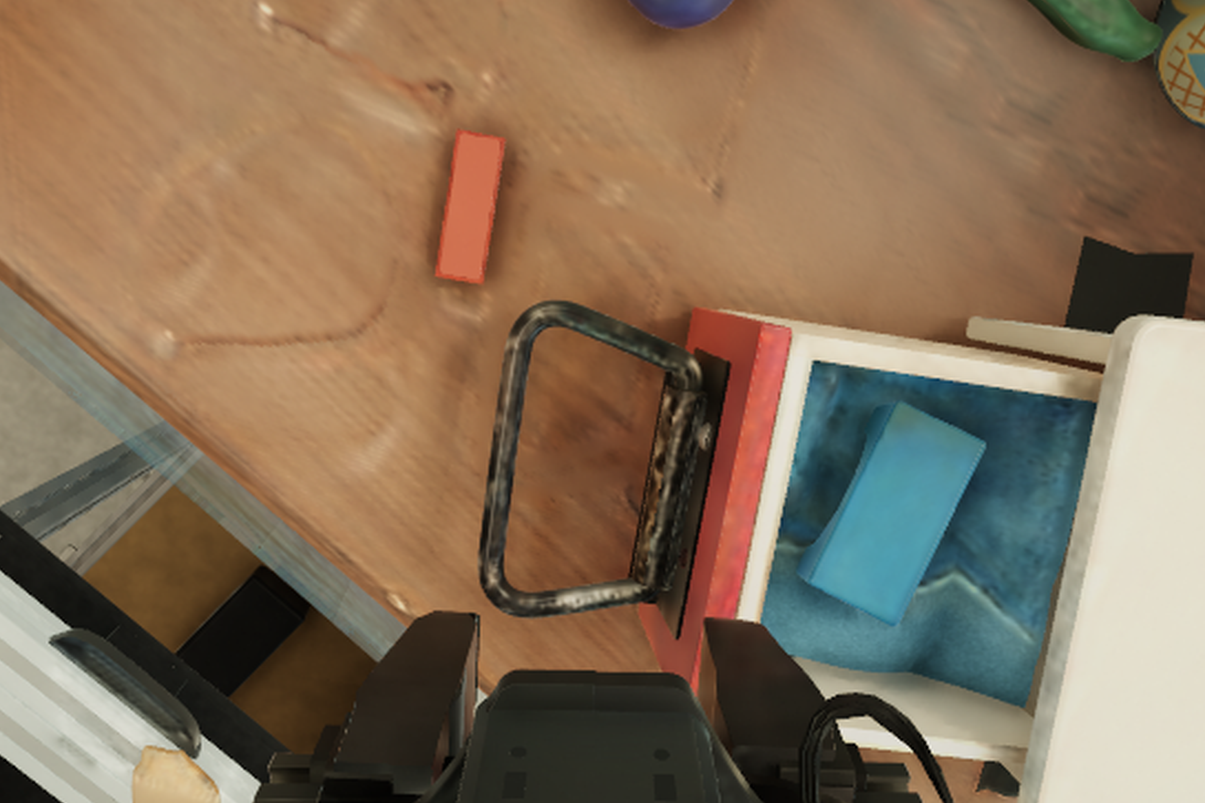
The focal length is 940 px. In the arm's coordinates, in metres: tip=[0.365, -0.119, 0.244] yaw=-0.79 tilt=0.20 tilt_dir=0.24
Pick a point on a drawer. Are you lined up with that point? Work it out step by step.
Drawer: pixel (721, 540)
Spot straight below the gripper: (546, 473)
Offset right in the image: about 0.043 m
Offset up in the image: about 0.001 m
Image right, in the arm's axes = (cos(yaw), sin(yaw)) = (cos(-0.79), sin(-0.79)) = (0.704, -0.710)
Image up, in the arm's axes = (-sin(yaw), cos(yaw)) = (0.710, 0.704)
Move = offset right * image right + offset up * image up = 0.043 * (0.704, -0.710) + 0.001 * (0.710, 0.704) = (0.031, -0.030) m
Goal = tip + move = (0.365, -0.119) + (0.031, -0.030) = (0.396, -0.149) m
Length of the move = sqrt(0.031^2 + (-0.030)^2) = 0.043 m
Lined up (within 0.02 m)? 0.043 >= 0.02, so no
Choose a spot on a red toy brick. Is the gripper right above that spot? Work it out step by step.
Red toy brick: pixel (469, 202)
Spot straight below the gripper: (546, 473)
Offset right in the image: about -0.025 m
Offset up in the image: about 0.094 m
Image right, in the arm's axes = (cos(yaw), sin(yaw)) = (cos(-0.79), sin(-0.79)) = (0.704, -0.710)
Image up, in the arm's axes = (-sin(yaw), cos(yaw)) = (0.710, 0.704)
Move = offset right * image right + offset up * image up = -0.025 * (0.704, -0.710) + 0.094 * (0.710, 0.704) = (0.049, 0.084) m
Goal = tip + move = (0.365, -0.119) + (0.049, 0.084) = (0.414, -0.035) m
Length of the move = sqrt(0.049^2 + 0.084^2) = 0.097 m
Lined up (within 0.02 m)? 0.097 >= 0.02, so no
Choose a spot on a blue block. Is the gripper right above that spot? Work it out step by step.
Blue block: pixel (934, 476)
Spot straight below the gripper: (546, 473)
Offset right in the image: about 0.109 m
Offset up in the image: about 0.015 m
Image right, in the arm's axes = (cos(yaw), sin(yaw)) = (cos(-0.79), sin(-0.79)) = (0.704, -0.710)
Image up, in the arm's axes = (-sin(yaw), cos(yaw)) = (0.710, 0.704)
Move = offset right * image right + offset up * image up = 0.109 * (0.704, -0.710) + 0.015 * (0.710, 0.704) = (0.087, -0.067) m
Goal = tip + move = (0.365, -0.119) + (0.087, -0.067) = (0.452, -0.186) m
Length of the move = sqrt(0.087^2 + (-0.067)^2) = 0.110 m
Lined up (within 0.02 m)? 0.110 >= 0.02, so no
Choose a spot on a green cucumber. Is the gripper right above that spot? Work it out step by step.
Green cucumber: pixel (1099, 29)
Spot straight below the gripper: (546, 473)
Offset right in the image: about 0.185 m
Offset up in the image: about 0.151 m
Image right, in the arm's axes = (cos(yaw), sin(yaw)) = (cos(-0.79), sin(-0.79)) = (0.704, -0.710)
Image up, in the arm's axes = (-sin(yaw), cos(yaw)) = (0.710, 0.704)
Move = offset right * image right + offset up * image up = 0.185 * (0.704, -0.710) + 0.151 * (0.710, 0.704) = (0.237, -0.025) m
Goal = tip + move = (0.365, -0.119) + (0.237, -0.025) = (0.602, -0.144) m
Length of the move = sqrt(0.237^2 + (-0.025)^2) = 0.238 m
Lined up (within 0.02 m)? 0.238 >= 0.02, so no
